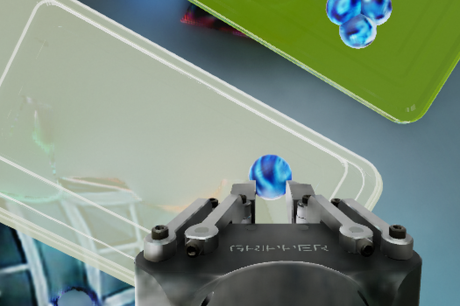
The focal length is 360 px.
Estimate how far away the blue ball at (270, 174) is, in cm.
22.4
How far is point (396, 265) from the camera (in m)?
0.111
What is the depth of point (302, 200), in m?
0.164
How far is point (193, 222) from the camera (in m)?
0.132
